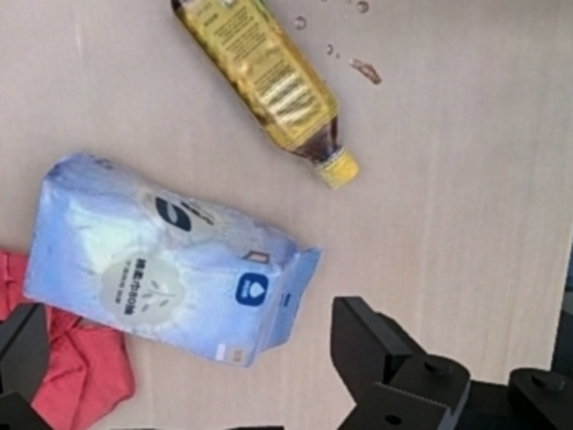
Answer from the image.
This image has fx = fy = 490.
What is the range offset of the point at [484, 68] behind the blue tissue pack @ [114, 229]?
124 mm.

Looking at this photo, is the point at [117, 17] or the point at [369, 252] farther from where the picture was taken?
The point at [369, 252] is further away.

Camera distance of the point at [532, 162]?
Close to 524 mm.

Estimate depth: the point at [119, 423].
That's 493 mm.

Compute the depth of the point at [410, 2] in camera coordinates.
About 461 mm from the camera.

